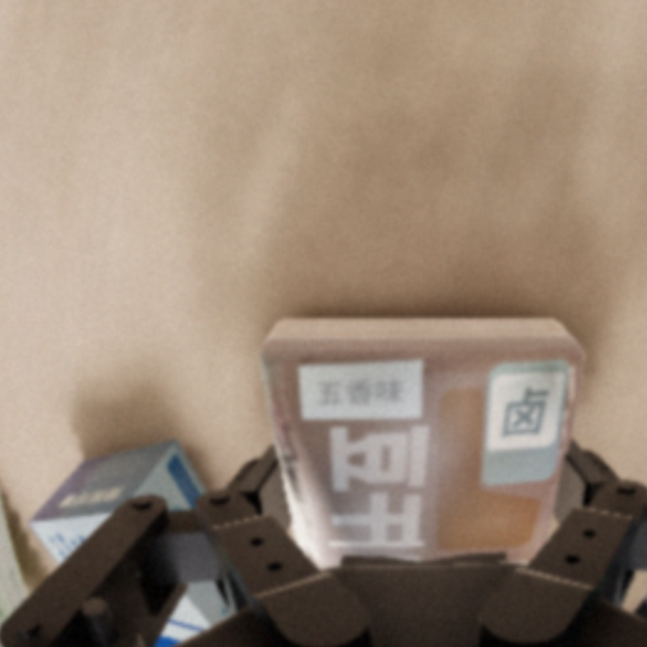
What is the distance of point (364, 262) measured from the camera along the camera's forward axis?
0.457ft

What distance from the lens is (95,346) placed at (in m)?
0.166

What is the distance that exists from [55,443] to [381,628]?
17.9 centimetres

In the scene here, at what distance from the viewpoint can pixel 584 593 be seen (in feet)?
0.166

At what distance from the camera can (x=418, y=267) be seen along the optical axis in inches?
5.38

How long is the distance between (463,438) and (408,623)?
0.062m

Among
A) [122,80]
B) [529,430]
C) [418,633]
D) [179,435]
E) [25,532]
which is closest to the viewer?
[418,633]

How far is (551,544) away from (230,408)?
118mm

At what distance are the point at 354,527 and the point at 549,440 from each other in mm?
62

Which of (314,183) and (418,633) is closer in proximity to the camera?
(418,633)

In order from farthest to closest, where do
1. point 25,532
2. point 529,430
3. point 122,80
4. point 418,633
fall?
point 25,532
point 122,80
point 529,430
point 418,633

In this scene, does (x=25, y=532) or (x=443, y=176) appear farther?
(x=25, y=532)

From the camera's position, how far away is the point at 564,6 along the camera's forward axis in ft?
0.340

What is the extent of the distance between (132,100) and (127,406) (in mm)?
107

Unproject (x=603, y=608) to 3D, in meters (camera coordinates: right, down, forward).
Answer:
(0.041, 0.045, 0.056)

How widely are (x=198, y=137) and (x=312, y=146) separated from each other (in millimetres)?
36

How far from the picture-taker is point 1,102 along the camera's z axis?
0.470 feet

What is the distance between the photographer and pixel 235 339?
15.5 cm

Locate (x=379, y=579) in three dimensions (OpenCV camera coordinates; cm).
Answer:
(0.8, 4.4, 7.5)

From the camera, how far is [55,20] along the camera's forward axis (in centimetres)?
13.1

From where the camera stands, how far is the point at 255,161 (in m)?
0.135

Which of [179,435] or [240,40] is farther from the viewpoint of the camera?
[179,435]

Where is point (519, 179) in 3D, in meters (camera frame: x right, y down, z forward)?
(0.054, -0.041, 0.123)
